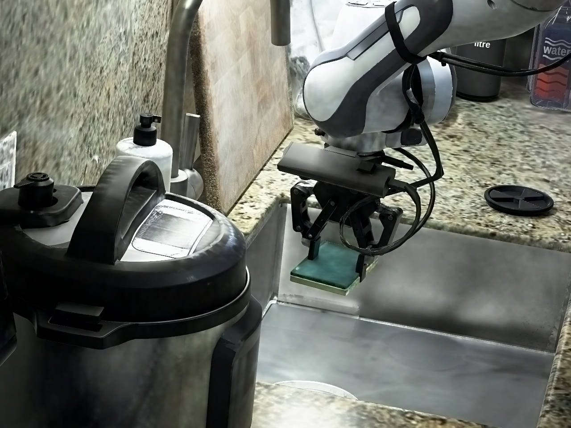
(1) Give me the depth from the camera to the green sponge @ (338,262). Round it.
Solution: I'd say 233 centimetres.
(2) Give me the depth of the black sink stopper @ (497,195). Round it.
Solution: It's about 243 centimetres away.
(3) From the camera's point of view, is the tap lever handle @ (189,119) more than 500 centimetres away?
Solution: No
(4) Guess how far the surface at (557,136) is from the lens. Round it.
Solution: About 271 centimetres from the camera.
